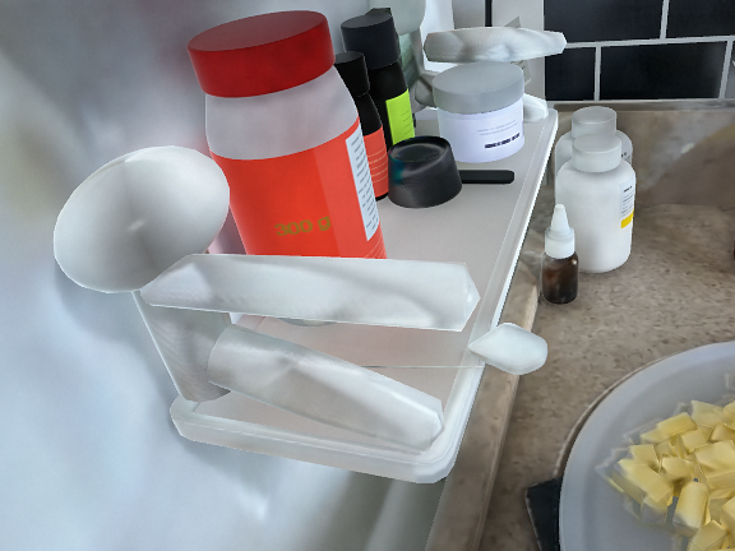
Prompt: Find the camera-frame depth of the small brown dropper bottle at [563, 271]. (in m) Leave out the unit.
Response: 0.492

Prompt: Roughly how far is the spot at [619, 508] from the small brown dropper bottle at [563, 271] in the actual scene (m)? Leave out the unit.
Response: 0.201

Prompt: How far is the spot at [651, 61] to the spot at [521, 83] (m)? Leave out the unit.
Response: 0.284

